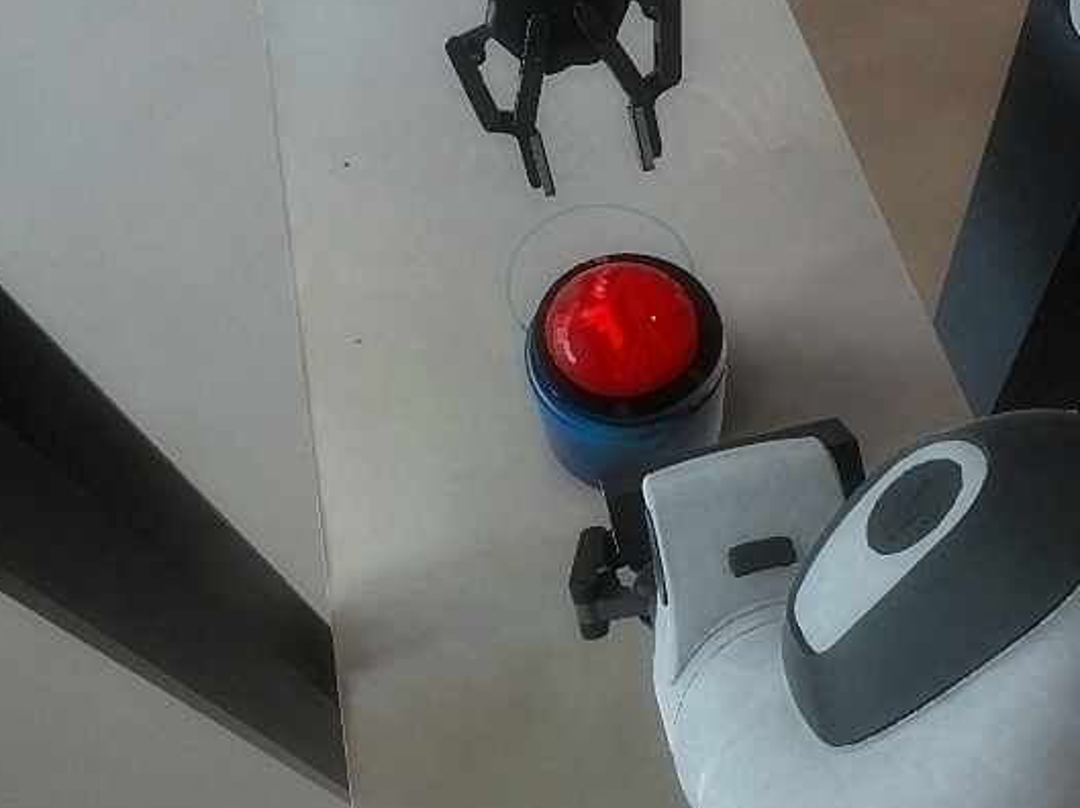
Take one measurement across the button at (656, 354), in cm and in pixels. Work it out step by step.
True size ~ 10.6 cm
Endpoints: (533, 395), (724, 332)
Apparent size = sqrt((724 - 533)**2 + (395 - 332)**2) = 201 px
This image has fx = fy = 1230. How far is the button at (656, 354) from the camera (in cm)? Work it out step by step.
Distance from the camera = focal length * true size / apparent size = 1230 * 10.6 / 201 = 64.9 cm
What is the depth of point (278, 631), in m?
0.649
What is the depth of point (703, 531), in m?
0.408
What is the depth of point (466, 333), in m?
0.790
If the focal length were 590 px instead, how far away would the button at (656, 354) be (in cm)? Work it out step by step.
Distance from the camera = focal length * true size / apparent size = 590 * 10.6 / 201 = 31.1 cm
